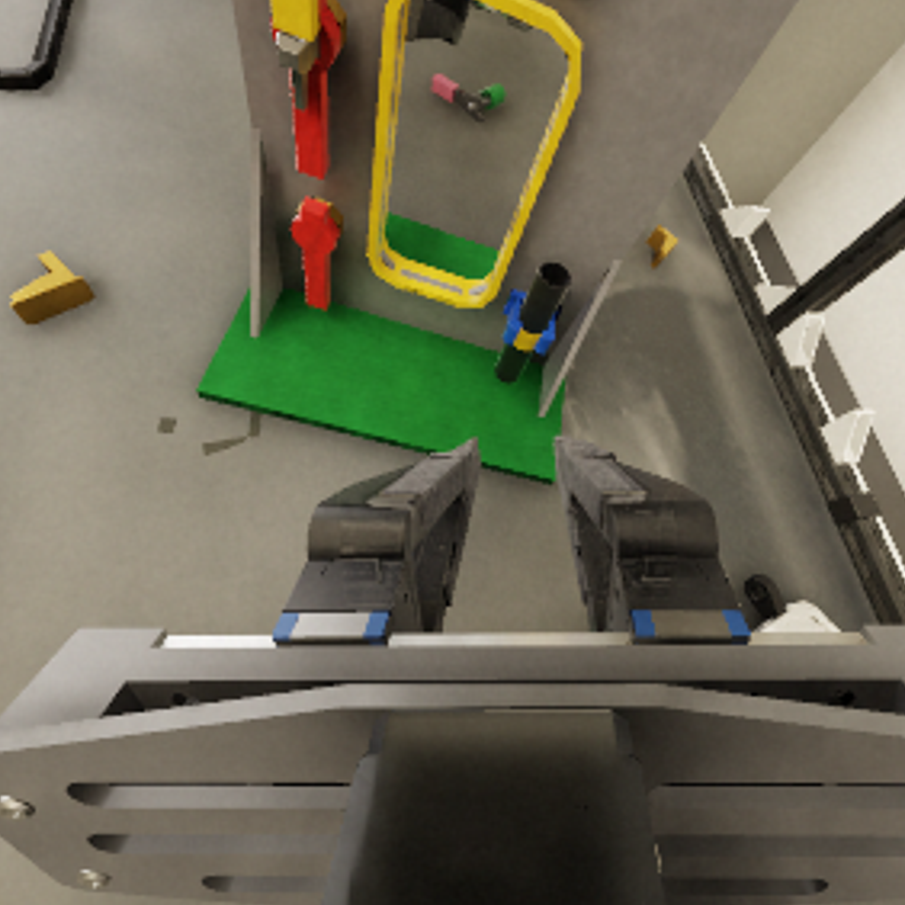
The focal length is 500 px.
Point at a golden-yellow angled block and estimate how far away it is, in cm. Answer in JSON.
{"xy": [72, 290], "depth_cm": 25.5}
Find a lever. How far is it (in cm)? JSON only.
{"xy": [316, 152], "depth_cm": 20.2}
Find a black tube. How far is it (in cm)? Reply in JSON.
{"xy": [540, 296], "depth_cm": 24.9}
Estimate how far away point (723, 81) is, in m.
0.18
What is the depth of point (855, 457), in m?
0.37
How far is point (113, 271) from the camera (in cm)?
27.9
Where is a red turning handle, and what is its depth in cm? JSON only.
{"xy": [309, 232], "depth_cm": 23.9}
